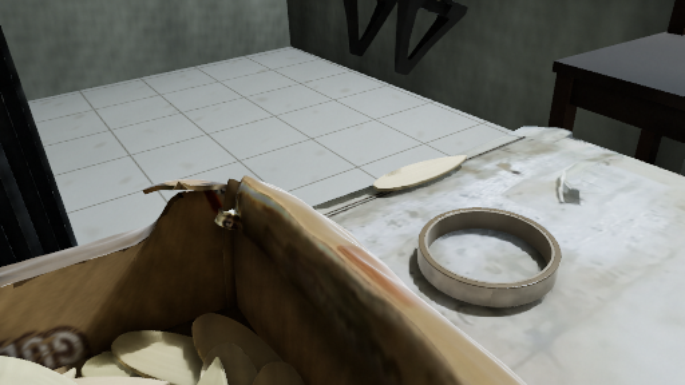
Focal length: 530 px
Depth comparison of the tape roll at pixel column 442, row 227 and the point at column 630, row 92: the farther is the point at column 630, row 92.
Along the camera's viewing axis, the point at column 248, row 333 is 300 mm out.
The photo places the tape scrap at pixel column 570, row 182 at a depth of 459 mm.
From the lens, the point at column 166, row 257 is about 313 mm away.
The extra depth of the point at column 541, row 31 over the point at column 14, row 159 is 1156 mm.
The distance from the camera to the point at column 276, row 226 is 265 mm.
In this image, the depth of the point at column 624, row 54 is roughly 1262 mm.
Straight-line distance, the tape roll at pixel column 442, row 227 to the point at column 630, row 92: 898 mm.
